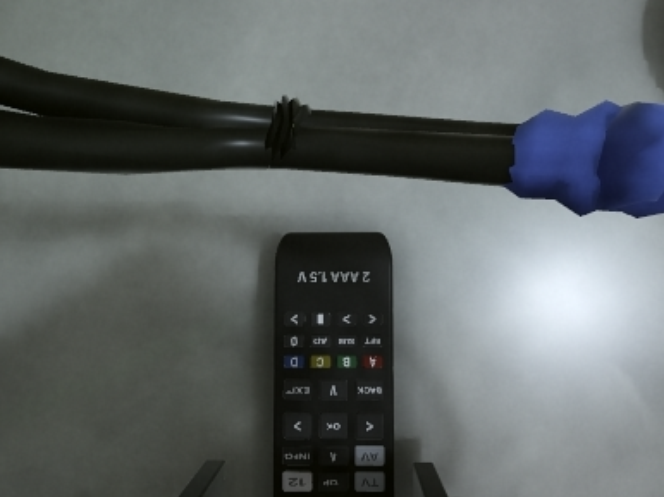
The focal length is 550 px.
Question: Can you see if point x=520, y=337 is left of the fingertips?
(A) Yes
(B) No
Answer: (B)

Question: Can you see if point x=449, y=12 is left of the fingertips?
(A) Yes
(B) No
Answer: (B)

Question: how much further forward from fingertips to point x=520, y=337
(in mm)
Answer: 15 mm

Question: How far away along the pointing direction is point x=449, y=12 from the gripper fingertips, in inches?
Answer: 0.6 in

